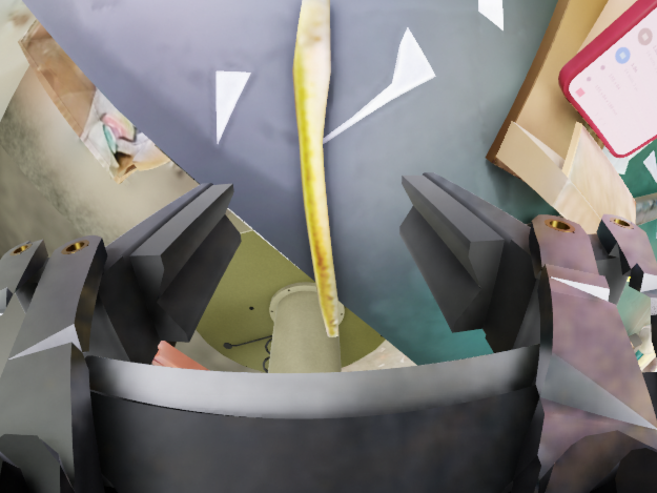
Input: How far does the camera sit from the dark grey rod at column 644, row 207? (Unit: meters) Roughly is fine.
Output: 0.16 metres
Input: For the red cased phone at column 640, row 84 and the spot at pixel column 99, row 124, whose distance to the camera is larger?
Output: the spot at pixel column 99, row 124
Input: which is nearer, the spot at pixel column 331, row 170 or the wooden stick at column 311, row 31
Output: the wooden stick at column 311, row 31
